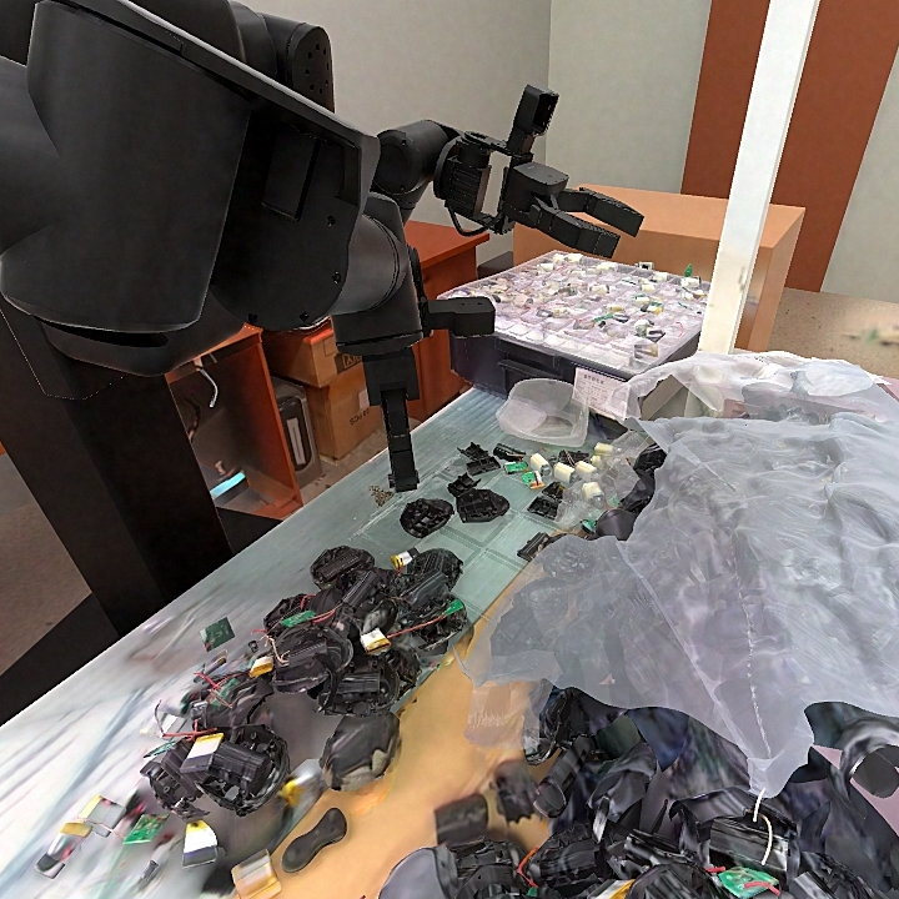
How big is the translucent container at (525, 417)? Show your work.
Actual size ~ 11.4 cm
Opposite edges: (504, 402), (588, 419)
Size in pixels = sqrt((588 - 504)**2 + (419 - 402)**2) = 86 px
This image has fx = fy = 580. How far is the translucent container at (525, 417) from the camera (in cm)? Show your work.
Distance from the camera = focal length * actual size / size in pixels = 580 * 11.4 / 86 = 76.9 cm
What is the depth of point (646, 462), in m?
0.661
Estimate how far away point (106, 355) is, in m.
0.604
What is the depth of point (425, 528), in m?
0.638
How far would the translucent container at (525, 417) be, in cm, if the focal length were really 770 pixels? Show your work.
Distance from the camera = focal length * actual size / size in pixels = 770 * 11.4 / 86 = 102.1 cm
